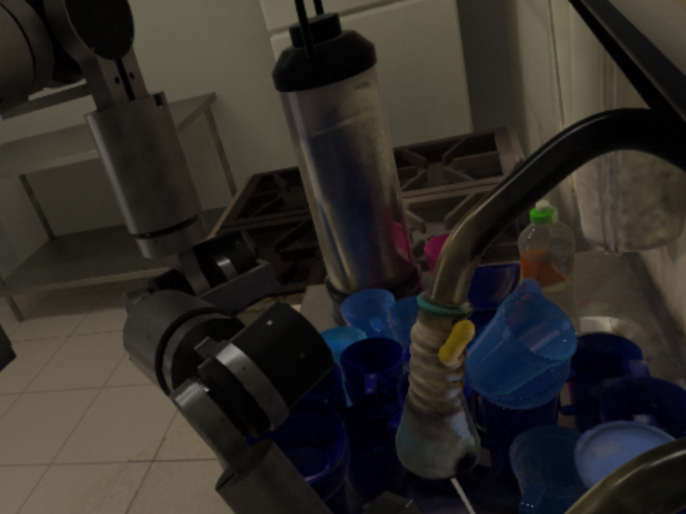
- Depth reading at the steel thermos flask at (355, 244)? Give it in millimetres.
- about 954 millimeters
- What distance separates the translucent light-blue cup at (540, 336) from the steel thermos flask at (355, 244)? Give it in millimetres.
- about 357 millimeters
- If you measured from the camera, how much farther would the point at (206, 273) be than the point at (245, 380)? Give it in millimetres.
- about 246 millimeters
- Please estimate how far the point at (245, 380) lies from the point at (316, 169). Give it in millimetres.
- about 547 millimeters
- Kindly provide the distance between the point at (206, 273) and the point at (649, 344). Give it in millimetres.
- about 589 millimeters
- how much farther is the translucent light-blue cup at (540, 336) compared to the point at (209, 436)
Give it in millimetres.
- about 275 millimeters
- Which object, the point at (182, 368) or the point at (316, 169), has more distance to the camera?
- the point at (316, 169)
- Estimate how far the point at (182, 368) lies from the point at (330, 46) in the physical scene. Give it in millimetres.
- about 533 millimeters
